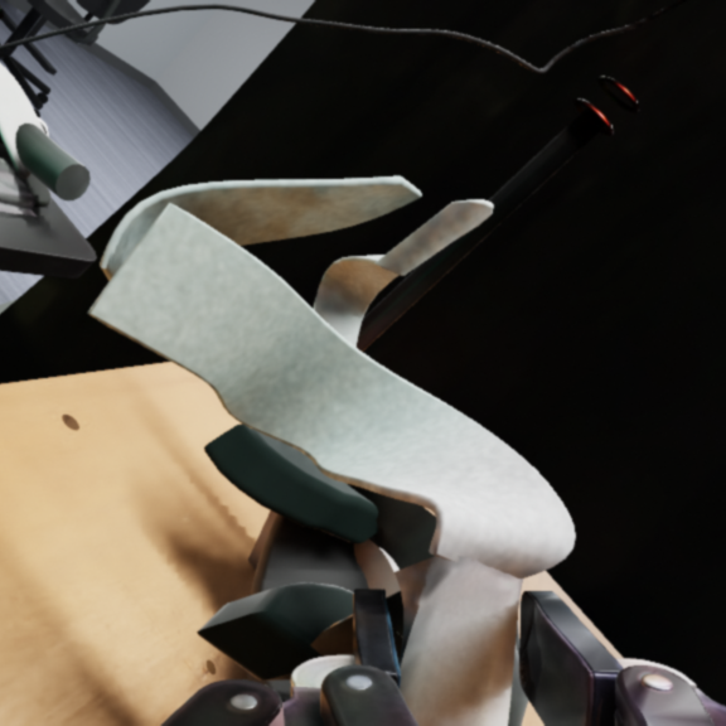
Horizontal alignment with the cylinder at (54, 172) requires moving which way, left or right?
Left.

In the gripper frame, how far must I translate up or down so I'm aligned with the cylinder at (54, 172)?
157 mm up.

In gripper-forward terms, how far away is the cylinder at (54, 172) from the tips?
308 mm.

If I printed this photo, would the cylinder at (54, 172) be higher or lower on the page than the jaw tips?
Higher.

